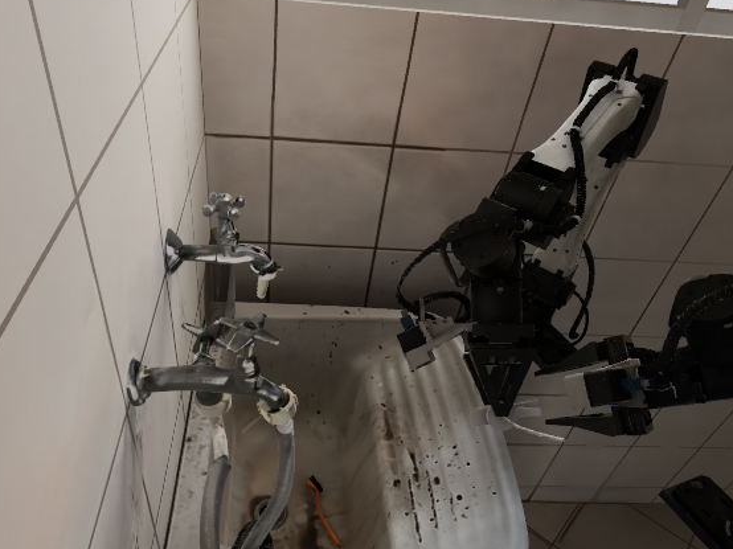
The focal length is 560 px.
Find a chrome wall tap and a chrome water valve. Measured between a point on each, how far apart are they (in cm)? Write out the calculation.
Chrome wall tap: pixel (245, 253), depth ≈ 64.2 cm
Chrome water valve: pixel (240, 380), depth ≈ 48.3 cm
Gap across the image ≈ 13.6 cm
Depth gap = 64.2 - 48.3 = 15.9 cm
Total distance = √(gap across the image² + depth gap²) = √(13.6² + 15.9²) = 20.9 cm
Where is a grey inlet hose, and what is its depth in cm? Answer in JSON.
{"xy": [287, 449], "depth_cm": 55.3}
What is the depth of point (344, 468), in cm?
111.6
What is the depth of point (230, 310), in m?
0.941
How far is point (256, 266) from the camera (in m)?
0.655
